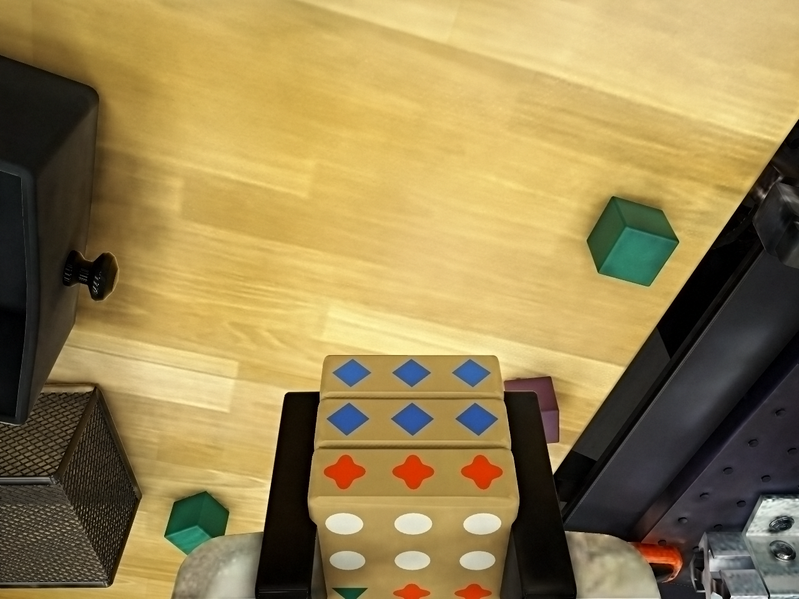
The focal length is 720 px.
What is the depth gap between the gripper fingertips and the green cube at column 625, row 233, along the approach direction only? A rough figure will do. Roughly 16 centimetres.
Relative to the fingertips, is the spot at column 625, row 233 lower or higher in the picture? Higher.
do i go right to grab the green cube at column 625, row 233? yep
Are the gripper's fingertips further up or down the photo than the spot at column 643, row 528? Up.
